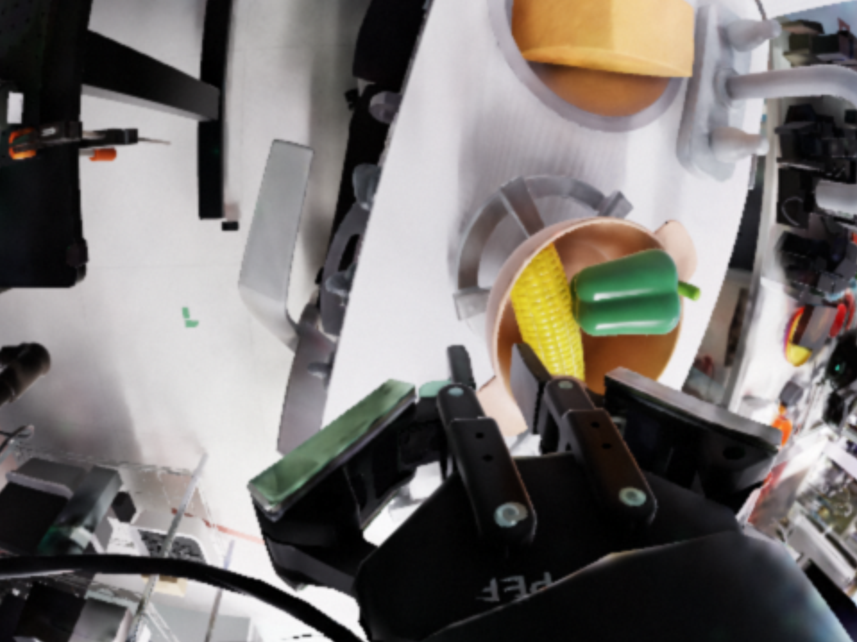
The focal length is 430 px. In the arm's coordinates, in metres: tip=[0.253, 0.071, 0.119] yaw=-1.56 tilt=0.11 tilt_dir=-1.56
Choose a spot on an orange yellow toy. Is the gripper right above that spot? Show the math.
Orange yellow toy: pixel (564, 15)
Going straight down, the gripper lands at: (440, 293)
Offset right in the picture ≈ 0.075 m
Offset up in the picture ≈ 0.180 m
Picture right, in the arm's axes = (cos(yaw), sin(yaw)) = (cos(-1.56), sin(-1.56)) = (0.011, -1.000)
Picture up, in the arm's axes = (-sin(yaw), cos(yaw)) = (1.000, 0.011)
Move = offset right × picture right + offset up × picture up = 0.075 × (0.011, -1.000) + 0.180 × (1.000, 0.011) = (0.181, -0.073) m
Goal = tip + move = (0.253, 0.071) + (0.181, -0.073) = (0.434, -0.002) m
Distance to move = √(0.181² + (-0.073)²) = 0.195 m
Lined up (within 0.02 m)? 0.195 ≥ 0.02, so no
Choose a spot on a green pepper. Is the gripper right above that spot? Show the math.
Green pepper: pixel (650, 292)
Going straight down, the gripper lands at: (440, 293)
Offset right in the picture ≈ 0.089 m
Offset up in the picture ≈ 0.023 m
Picture right, in the arm's axes = (cos(yaw), sin(yaw)) = (cos(-1.56), sin(-1.56)) = (0.011, -1.000)
Picture up, in the arm's axes = (-sin(yaw), cos(yaw)) = (1.000, 0.011)
Move = offset right × picture right + offset up × picture up = 0.089 × (0.011, -1.000) + 0.023 × (1.000, 0.011) = (0.024, -0.089) m
Goal = tip + move = (0.253, 0.071) + (0.024, -0.089) = (0.277, -0.018) m
Distance to move = √(0.024² + (-0.089)²) = 0.092 m
Lined up (within 0.02 m)? 0.092 ≥ 0.02, so no
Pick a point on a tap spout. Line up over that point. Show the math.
Tap spout: pixel (798, 79)
Going straight down, the gripper lands at: (440, 293)
Offset right in the picture ≈ 0.222 m
Offset up in the picture ≈ 0.158 m
Picture right, in the arm's axes = (cos(yaw), sin(yaw)) = (cos(-1.56), sin(-1.56)) = (0.011, -1.000)
Picture up, in the arm's axes = (-sin(yaw), cos(yaw)) = (1.000, 0.011)
Move = offset right × picture right + offset up × picture up = 0.222 × (0.011, -1.000) + 0.158 × (1.000, 0.011) = (0.160, -0.220) m
Goal = tip + move = (0.253, 0.071) + (0.160, -0.220) = (0.413, -0.149) m
Distance to move = √(0.160² + (-0.220)²) = 0.272 m
Lined up before the move (within 0.02 m)? 0.272 ≥ 0.02, so no
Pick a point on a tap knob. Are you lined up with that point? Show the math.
Tap knob: pixel (748, 40)
Going straight down, the gripper lands at: (440, 293)
Offset right in the picture ≈ 0.237 m
Offset up in the picture ≈ 0.199 m
Picture right, in the arm's axes = (cos(yaw), sin(yaw)) = (cos(-1.56), sin(-1.56)) = (0.011, -1.000)
Picture up, in the arm's axes = (-sin(yaw), cos(yaw)) = (1.000, 0.011)
Move = offset right × picture right + offset up × picture up = 0.237 × (0.011, -1.000) + 0.199 × (1.000, 0.011) = (0.202, -0.235) m
Goal = tip + move = (0.253, 0.071) + (0.202, -0.235) = (0.455, -0.164) m
Distance to move = √(0.202² + (-0.235)²) = 0.310 m
Lined up (within 0.02 m)? 0.310 ≥ 0.02, so no
